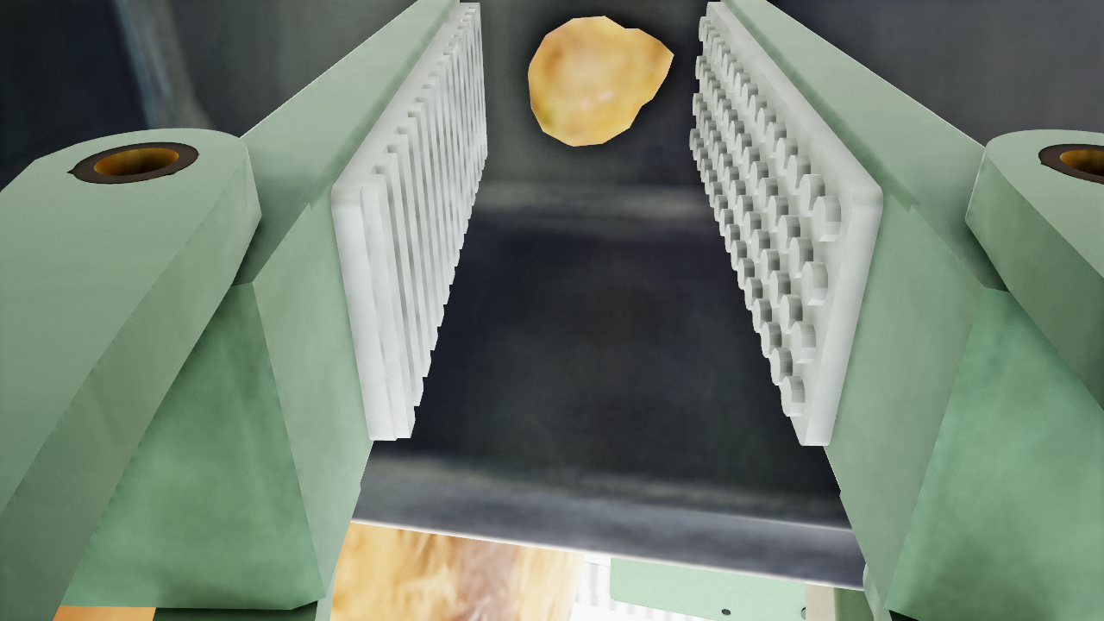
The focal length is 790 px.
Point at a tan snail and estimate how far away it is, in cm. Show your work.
Position in the image: (576, 92)
Opposite edges: (559, 139), (621, 26)
Apparent span = sqrt((621 - 559)^2 + (139 - 26)^2) = 129 px
Real span: about 1.9 cm
Depth = focal length * real span / apparent span = 790 * 1.9 / 129 = 11.6 cm
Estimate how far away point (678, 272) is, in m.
0.128
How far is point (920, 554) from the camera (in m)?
0.048
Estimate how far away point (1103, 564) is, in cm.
4.7
